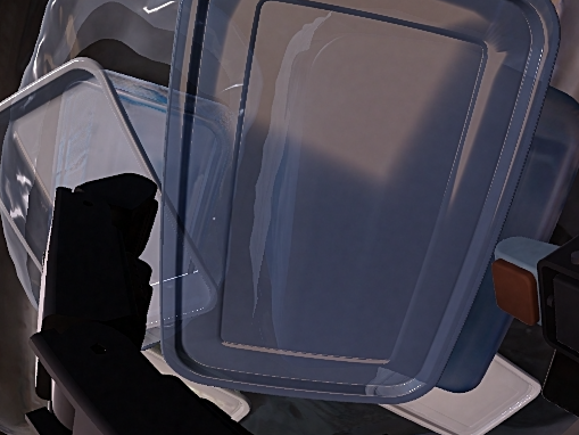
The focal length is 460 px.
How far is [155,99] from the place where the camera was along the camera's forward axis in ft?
0.78

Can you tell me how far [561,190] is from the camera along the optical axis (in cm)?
16.1

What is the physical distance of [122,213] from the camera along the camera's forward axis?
0.11 meters

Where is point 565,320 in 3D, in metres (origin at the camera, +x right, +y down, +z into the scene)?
(0.075, 0.030, 0.110)

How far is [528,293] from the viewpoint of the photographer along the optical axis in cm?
12.0

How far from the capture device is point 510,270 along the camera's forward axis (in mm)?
125

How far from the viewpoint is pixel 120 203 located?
4.31 inches

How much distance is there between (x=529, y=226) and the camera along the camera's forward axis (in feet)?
0.56

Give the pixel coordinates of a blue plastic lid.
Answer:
(385, 144)

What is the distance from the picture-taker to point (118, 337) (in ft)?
0.22

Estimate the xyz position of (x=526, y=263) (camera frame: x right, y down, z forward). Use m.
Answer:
(0.068, 0.015, 0.123)
